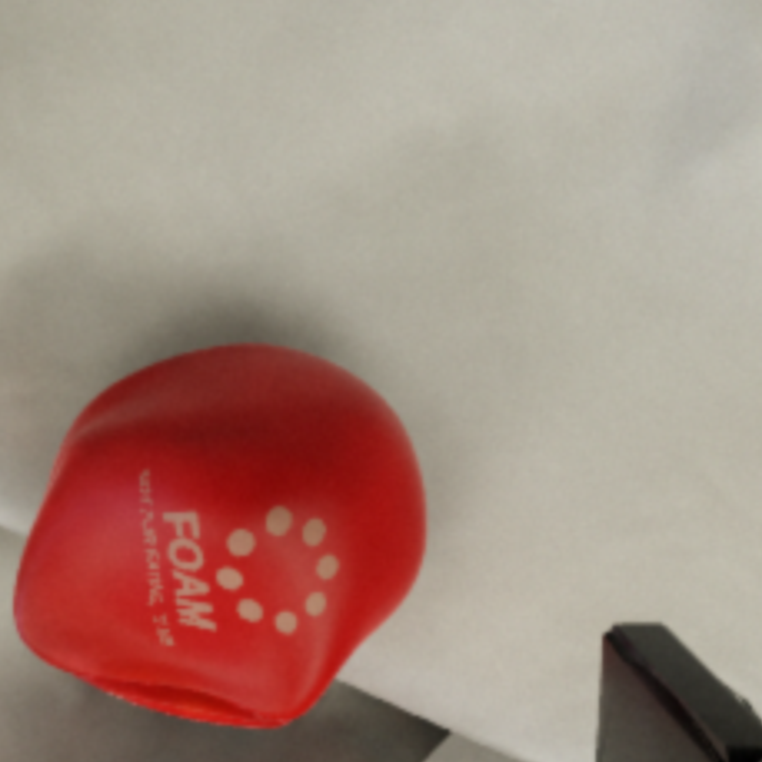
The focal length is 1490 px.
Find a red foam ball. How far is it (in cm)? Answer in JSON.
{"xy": [171, 597], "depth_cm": 20.6}
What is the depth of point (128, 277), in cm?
23.7
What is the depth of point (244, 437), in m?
0.199
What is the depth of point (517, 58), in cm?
23.5
